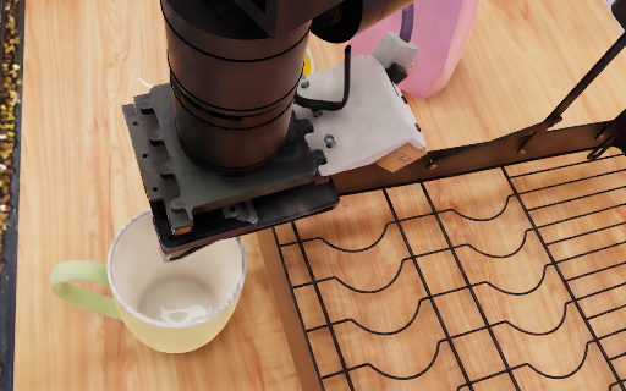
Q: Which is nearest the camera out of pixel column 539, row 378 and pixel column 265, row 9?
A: Pixel column 265, row 9.
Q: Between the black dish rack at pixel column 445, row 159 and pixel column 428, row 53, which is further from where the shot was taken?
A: Pixel column 428, row 53.
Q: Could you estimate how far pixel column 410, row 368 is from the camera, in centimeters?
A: 44.2 cm.
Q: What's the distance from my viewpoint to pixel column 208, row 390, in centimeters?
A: 40.3 cm.
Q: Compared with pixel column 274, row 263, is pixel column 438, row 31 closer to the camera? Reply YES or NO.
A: NO.
